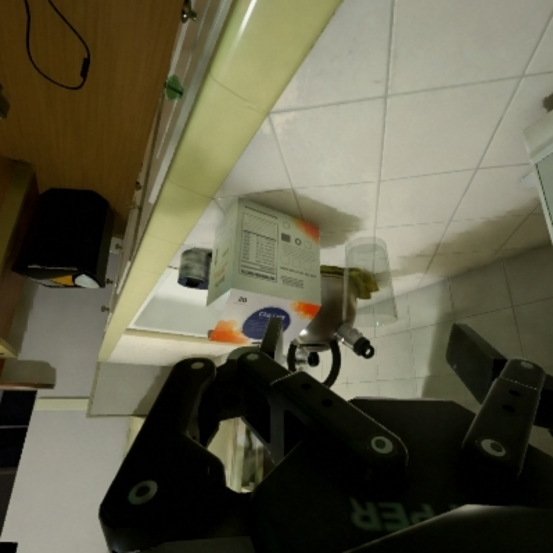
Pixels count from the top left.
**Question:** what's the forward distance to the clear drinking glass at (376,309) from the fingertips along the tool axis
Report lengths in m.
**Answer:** Looks like 0.262 m.

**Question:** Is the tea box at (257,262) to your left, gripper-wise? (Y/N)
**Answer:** Y

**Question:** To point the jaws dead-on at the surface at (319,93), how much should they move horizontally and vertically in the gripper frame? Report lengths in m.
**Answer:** In gripper coordinates, pointing the fingers straight at the surface at (319,93) calls for a shift of 0.022 m to the left and 0.148 m up.

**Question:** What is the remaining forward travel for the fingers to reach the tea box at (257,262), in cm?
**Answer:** 23.1 cm from the fingertips.

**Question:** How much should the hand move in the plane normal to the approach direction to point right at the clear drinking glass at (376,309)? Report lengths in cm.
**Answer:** Move the gripper 6.7 cm to the right and 9.5 cm down.

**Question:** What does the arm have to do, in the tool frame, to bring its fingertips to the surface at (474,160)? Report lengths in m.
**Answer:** The TCP reaches the surface at (474,160) after a tool-frame translation of 0.153 m to the right, 0.100 m up and 0.224 m forward.

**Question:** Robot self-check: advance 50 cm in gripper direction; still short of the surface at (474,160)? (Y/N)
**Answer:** N

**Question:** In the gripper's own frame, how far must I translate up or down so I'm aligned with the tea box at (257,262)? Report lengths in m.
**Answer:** In the gripper's own frame, the vertical correction needed to align with the tea box at (257,262) is 0.019 m down.

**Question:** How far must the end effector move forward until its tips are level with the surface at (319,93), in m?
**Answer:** About 0.162 m, forward only.

